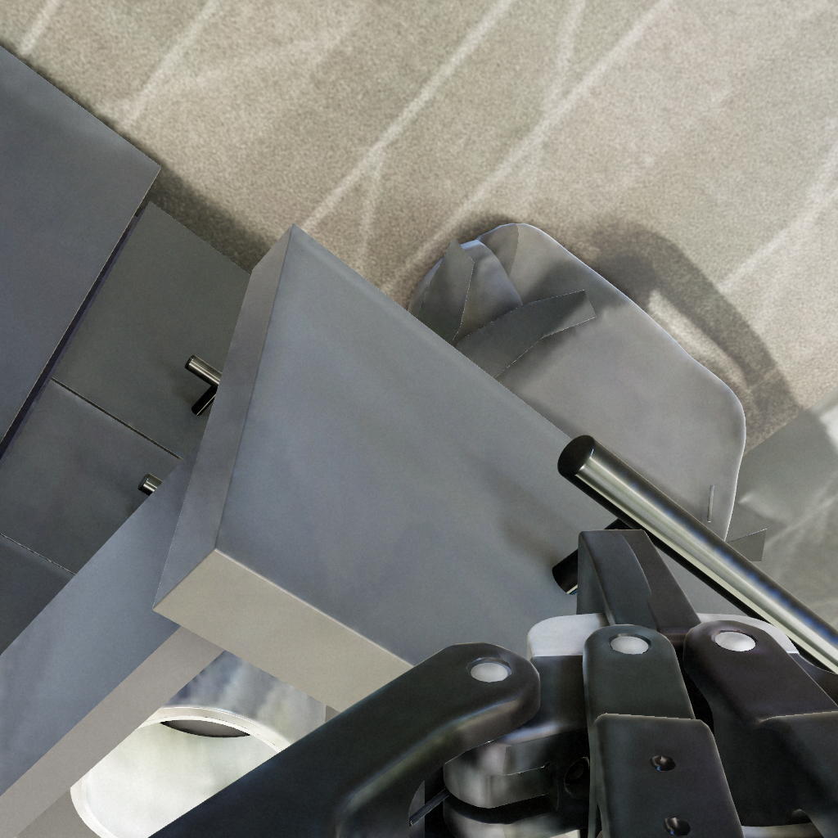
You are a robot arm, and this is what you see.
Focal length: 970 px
The approach-axis offset between the TCP and the spot at pixel (403, 584) is 3.3 centimetres.
In the gripper frame, the spot at pixel (417, 611)'s up/down displacement from the approach line is 2.1 centimetres down.
The forward offset of the spot at pixel (349, 276) from the gripper's fingertips along the tool axis is 13.6 centimetres.
